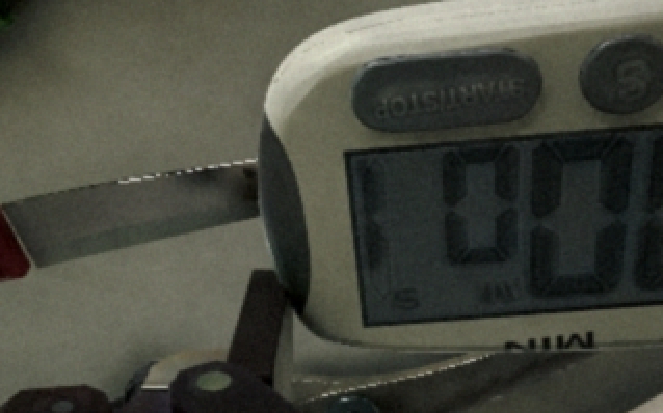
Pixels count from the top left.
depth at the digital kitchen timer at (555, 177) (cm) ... 13.0
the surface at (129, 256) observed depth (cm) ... 23.8
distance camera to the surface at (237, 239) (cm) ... 23.5
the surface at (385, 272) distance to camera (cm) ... 14.0
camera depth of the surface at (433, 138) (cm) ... 12.7
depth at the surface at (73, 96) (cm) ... 21.5
